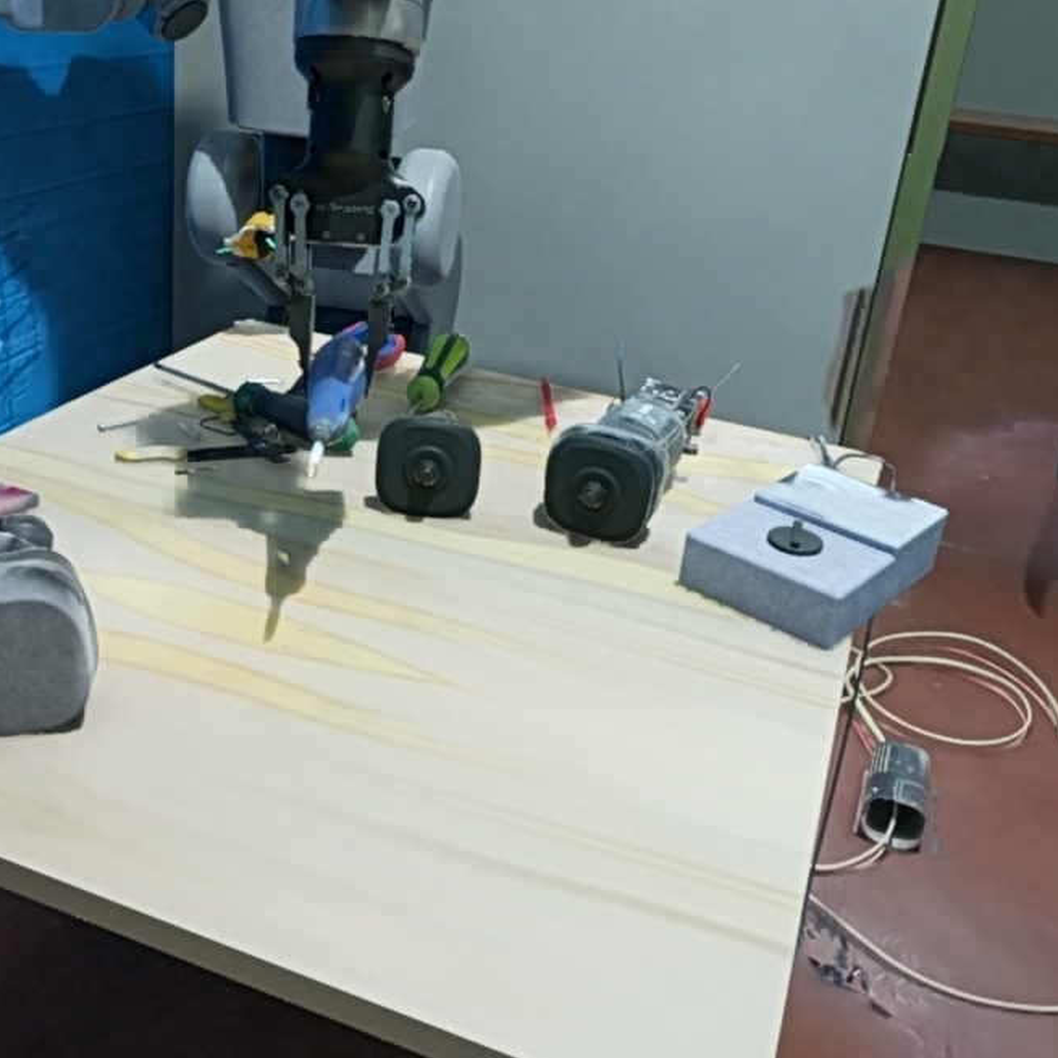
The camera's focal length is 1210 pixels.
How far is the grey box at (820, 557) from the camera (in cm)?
77.4
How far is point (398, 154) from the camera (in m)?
1.733
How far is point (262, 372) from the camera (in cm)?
105.5
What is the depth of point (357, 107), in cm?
68.4
